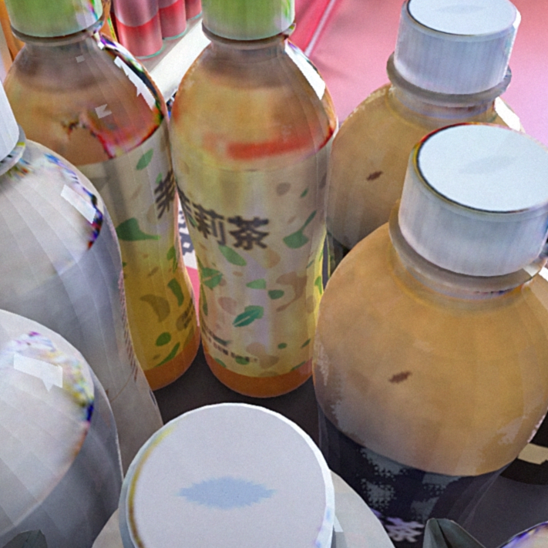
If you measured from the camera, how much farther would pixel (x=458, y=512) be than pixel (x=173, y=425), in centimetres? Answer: By about 10.8 centimeters.
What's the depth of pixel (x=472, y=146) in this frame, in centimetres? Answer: 14.6 centimeters, roughly.
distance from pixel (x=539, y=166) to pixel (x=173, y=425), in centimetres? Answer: Somewhere around 9.5 centimeters.
